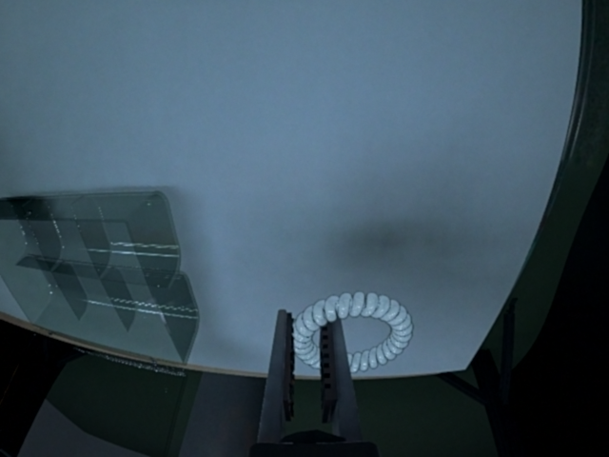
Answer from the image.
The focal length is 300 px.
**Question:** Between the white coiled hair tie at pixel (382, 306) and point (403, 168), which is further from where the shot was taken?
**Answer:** point (403, 168)

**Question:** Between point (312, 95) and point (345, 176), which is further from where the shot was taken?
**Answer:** point (345, 176)

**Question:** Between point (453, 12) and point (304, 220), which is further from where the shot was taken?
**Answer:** point (304, 220)

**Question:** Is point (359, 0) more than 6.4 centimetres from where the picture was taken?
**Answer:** yes

